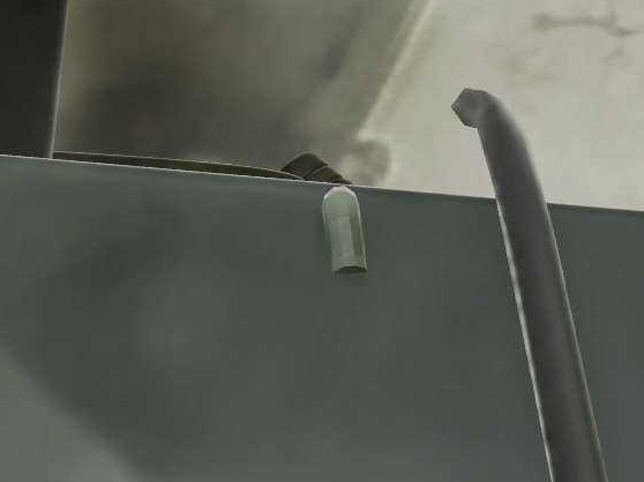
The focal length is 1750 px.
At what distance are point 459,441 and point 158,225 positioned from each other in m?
0.055

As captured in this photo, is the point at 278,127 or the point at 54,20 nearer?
the point at 54,20

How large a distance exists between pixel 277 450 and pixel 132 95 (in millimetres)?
1006

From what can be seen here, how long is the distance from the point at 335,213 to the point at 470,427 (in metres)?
0.037

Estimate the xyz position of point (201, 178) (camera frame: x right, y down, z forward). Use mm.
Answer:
(-18, -10, 264)

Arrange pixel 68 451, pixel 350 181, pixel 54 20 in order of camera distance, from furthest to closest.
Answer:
pixel 350 181 → pixel 54 20 → pixel 68 451

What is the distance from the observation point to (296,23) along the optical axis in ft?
4.151

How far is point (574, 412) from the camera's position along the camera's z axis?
17.1cm

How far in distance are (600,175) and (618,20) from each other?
0.132 meters

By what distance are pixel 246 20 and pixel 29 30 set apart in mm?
698

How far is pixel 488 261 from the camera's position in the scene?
259mm

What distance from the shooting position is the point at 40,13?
0.574 metres

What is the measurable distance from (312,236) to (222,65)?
997 mm

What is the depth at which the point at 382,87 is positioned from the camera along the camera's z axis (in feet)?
4.076

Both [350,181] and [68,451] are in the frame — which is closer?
[68,451]

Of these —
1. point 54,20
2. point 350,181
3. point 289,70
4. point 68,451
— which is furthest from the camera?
point 289,70

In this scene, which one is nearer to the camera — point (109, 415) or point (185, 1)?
point (109, 415)

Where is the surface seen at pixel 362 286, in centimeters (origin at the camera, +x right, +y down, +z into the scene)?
(0.6, 0.7, 25.7)

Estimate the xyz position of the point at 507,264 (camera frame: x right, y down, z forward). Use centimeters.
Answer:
(2.7, 0.4, 25.9)

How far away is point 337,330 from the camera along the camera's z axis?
0.831 ft

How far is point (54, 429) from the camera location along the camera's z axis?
0.245 m

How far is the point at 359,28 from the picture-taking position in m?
1.265

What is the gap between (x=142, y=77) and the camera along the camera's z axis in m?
1.241
